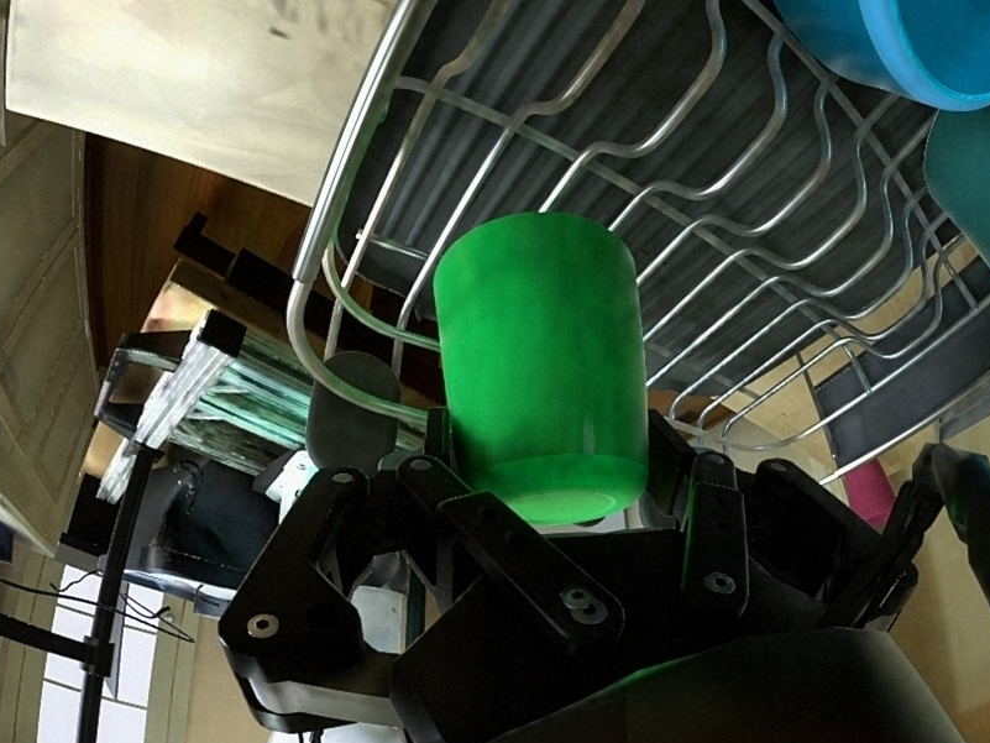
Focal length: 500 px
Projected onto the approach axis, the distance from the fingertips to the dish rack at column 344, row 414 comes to 2.8cm.
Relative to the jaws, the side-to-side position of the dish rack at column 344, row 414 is 7.5cm left.
